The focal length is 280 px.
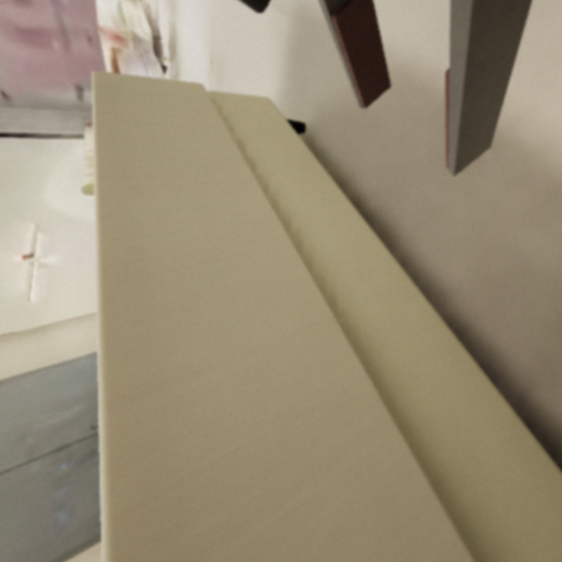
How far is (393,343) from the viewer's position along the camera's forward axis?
1.226ft

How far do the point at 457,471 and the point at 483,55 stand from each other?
0.376 m

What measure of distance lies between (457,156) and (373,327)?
1.006 ft

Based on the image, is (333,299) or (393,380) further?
(333,299)

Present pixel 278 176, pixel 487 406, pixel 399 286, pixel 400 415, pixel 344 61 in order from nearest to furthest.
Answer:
pixel 344 61 → pixel 400 415 → pixel 487 406 → pixel 399 286 → pixel 278 176

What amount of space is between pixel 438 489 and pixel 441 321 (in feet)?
0.656

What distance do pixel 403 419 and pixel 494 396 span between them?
0.144 meters

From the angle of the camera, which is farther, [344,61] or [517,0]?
[344,61]

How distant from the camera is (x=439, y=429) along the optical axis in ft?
1.077

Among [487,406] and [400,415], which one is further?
[487,406]

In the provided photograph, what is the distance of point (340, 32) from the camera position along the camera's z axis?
100 mm

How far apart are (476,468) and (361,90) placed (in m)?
0.384

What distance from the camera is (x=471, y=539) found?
11.21 inches

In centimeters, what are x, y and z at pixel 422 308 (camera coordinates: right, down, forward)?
(22.2, 3.0, 41.5)

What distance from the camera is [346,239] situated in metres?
0.462

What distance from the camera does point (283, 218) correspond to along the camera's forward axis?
0.456 meters

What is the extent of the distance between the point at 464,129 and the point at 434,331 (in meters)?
0.370

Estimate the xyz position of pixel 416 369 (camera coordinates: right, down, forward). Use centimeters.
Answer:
(17.8, 10.0, 36.1)

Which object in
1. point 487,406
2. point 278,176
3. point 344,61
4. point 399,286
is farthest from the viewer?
point 278,176

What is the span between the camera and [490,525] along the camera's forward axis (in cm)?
29.3

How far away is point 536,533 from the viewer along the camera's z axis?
296 millimetres

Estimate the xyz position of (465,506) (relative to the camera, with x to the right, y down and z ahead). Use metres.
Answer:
(0.183, 0.205, 0.297)

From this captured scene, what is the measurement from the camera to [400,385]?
34.6 centimetres
